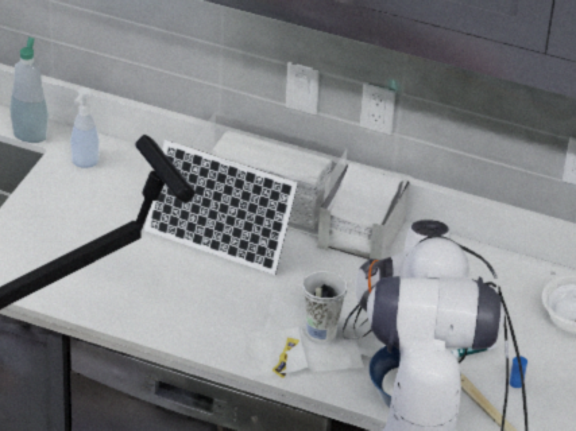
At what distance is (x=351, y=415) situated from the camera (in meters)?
3.930

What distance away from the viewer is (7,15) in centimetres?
448.5

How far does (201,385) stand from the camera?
4034 mm

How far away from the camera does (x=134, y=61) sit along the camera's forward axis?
442.6 cm

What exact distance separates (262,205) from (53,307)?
1.575 ft

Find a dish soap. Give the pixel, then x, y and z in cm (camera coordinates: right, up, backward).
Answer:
(26, 120), at (-57.9, 21.1, -448.0)

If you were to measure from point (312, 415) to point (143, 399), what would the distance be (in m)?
0.365

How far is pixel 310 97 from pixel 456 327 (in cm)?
117.4

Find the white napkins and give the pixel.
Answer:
[267,345]

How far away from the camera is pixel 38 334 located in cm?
416.6

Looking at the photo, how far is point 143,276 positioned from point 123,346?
0.638ft

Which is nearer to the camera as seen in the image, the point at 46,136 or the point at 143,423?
the point at 143,423

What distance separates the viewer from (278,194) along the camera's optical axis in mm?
4178

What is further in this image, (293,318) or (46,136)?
(46,136)

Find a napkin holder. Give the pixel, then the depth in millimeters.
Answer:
(397, 216), 4282 millimeters

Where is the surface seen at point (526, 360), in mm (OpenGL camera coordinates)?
(467, -283, -3966)

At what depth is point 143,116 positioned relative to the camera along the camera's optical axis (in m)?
4.482

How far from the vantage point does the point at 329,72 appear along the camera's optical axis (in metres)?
4.242

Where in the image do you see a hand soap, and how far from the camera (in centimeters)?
(88,143), 442.1 centimeters

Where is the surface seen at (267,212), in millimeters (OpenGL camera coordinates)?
(-42, 7, -4193)

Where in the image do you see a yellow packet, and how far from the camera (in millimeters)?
[279, 368], 3993 millimeters
